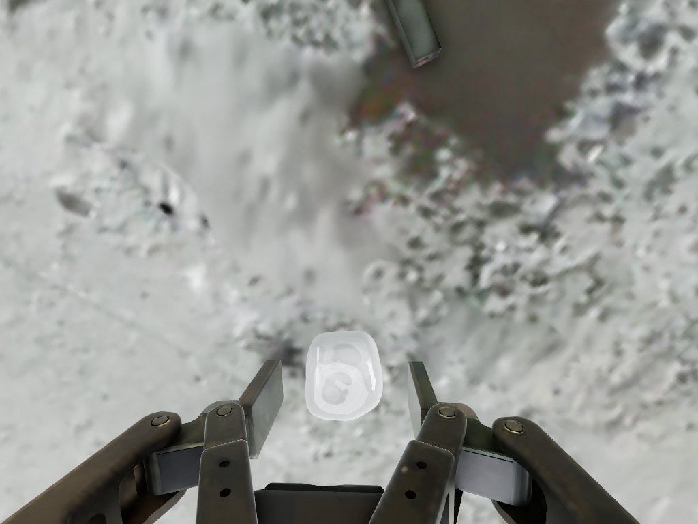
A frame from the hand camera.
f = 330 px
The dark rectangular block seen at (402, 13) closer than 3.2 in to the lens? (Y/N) N
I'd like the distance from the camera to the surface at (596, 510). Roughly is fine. 7 cm
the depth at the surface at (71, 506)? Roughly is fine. 8 cm
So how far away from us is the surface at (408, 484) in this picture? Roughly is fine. 7 cm
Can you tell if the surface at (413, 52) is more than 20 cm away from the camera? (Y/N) N
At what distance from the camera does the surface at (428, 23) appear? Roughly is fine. 13 cm
